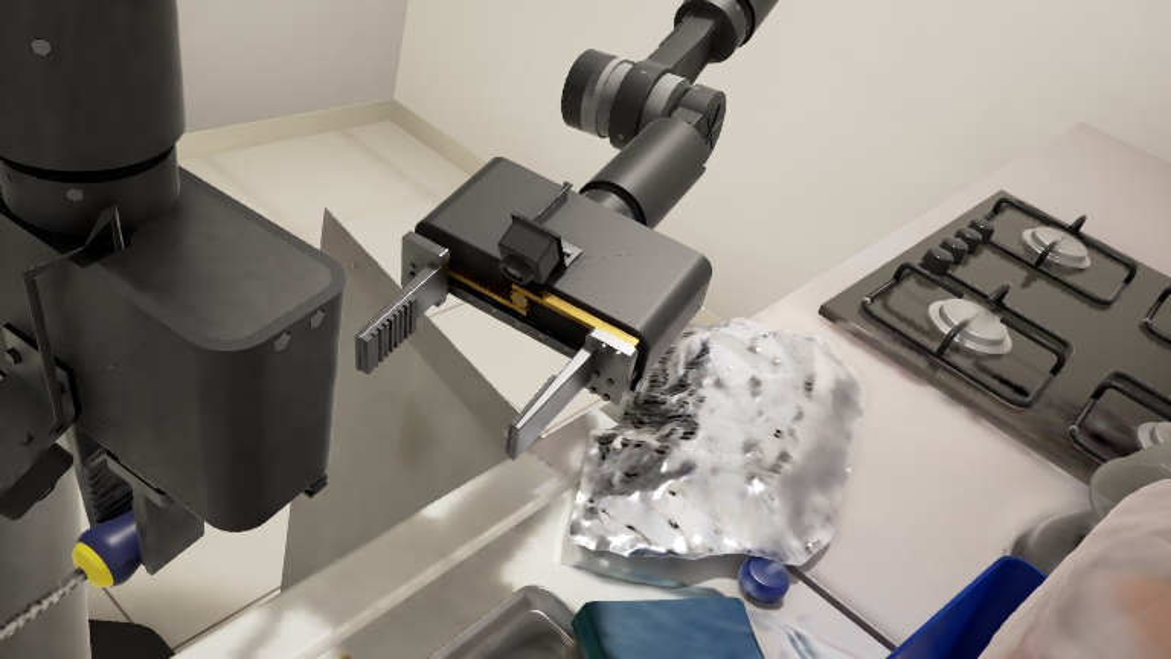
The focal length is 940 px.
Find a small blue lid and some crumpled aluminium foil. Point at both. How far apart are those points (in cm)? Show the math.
Small blue lid: pixel (753, 581), depth ≈ 63.3 cm
Crumpled aluminium foil: pixel (749, 470), depth ≈ 68.7 cm
Offset in the image plane ≈ 6.7 cm
Depth offset = 68.7 - 63.3 = 5.4 cm
Straight-line distance = √(offset in the image plane² + depth offset²) = √(6.7² + 5.4²) = 8.6 cm
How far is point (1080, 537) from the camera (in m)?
0.70
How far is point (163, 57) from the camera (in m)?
0.22
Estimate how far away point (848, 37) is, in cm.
207.8
